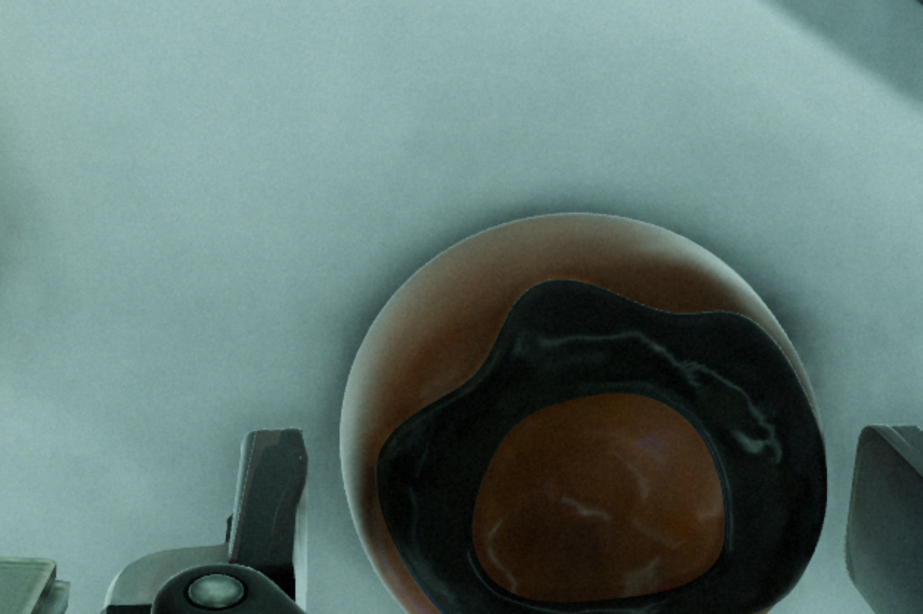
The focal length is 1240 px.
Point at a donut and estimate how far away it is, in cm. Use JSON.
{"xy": [545, 431], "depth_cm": 14.7}
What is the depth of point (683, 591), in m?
0.151
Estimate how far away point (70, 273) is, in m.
0.164
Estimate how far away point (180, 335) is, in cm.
16.7
